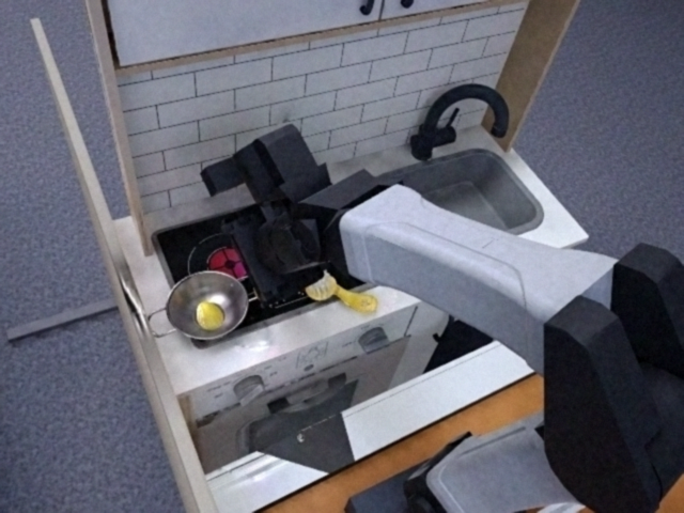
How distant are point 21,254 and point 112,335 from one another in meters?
0.335

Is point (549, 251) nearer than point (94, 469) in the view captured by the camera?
Yes

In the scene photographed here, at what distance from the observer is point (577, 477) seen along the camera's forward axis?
345 mm

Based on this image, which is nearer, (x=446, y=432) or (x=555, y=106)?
(x=446, y=432)

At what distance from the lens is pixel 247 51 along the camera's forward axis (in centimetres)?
64.7

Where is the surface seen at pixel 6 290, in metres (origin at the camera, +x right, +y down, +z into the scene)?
(-0.796, 0.080, 1.472)

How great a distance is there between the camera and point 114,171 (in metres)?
1.734

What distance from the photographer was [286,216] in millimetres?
541

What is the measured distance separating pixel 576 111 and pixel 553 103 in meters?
0.085

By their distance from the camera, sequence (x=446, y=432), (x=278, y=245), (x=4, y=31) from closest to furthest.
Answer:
(x=278, y=245), (x=446, y=432), (x=4, y=31)

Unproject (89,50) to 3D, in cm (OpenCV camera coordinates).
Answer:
(-82.7, -67.3, 202.8)

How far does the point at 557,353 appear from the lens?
0.309 m

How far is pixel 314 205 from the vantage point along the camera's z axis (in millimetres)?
465

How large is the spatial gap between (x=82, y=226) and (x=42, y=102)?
20.15 inches

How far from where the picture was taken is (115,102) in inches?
23.97

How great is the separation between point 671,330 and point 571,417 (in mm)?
71

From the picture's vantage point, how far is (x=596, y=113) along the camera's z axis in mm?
2171
